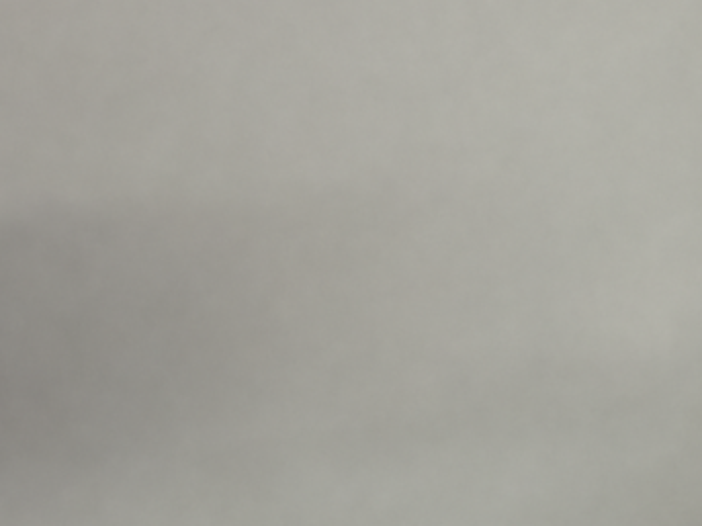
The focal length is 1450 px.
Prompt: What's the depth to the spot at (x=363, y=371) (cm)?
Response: 16.2

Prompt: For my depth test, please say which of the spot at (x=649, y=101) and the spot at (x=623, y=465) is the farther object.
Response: spot at (x=623, y=465)

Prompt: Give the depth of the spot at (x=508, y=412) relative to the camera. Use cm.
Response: 17.1

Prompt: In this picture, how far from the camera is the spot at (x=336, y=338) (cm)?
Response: 15.9

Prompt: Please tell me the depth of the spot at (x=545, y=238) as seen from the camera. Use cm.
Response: 15.7

